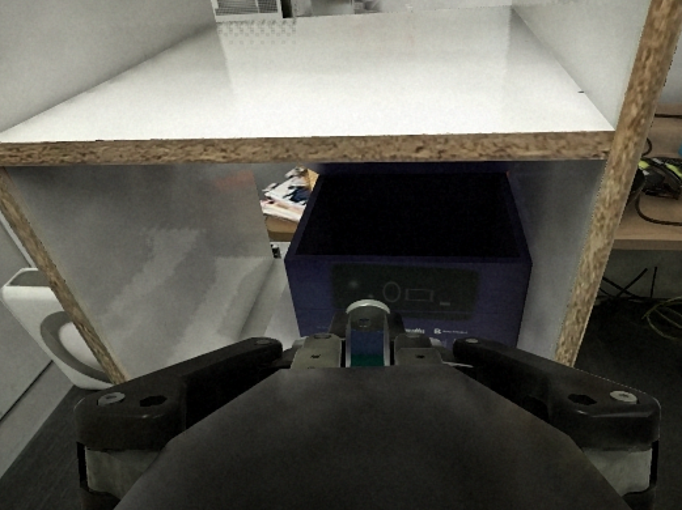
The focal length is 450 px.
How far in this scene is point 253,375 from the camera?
0.457 feet

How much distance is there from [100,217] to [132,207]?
0.111 feet

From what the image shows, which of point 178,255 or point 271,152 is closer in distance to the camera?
point 271,152

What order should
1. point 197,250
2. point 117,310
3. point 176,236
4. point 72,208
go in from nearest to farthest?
point 72,208 < point 117,310 < point 176,236 < point 197,250

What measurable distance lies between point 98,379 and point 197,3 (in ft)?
4.36

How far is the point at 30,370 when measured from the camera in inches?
60.53

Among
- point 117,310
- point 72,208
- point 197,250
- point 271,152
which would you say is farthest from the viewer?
point 197,250

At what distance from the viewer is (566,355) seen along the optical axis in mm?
248

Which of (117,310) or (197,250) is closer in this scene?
(117,310)

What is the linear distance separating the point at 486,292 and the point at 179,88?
24.5cm

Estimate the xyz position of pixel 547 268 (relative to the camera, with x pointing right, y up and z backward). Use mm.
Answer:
(125, -8, -265)

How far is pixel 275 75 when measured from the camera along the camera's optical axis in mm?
278

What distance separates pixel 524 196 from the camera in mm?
333

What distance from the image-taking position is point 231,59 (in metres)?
0.32

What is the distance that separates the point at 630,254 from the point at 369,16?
4.639ft

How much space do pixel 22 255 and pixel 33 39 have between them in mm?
1495

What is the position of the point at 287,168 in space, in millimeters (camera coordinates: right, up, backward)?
(-176, 289, -1499)

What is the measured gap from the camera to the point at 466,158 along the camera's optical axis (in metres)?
0.19

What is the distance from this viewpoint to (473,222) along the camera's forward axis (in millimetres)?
439

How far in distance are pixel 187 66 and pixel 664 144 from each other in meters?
1.05

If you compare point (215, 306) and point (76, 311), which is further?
point (215, 306)

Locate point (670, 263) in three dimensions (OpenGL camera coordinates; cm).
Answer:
(110.1, -2.8, -143.6)

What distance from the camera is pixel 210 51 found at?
0.35m
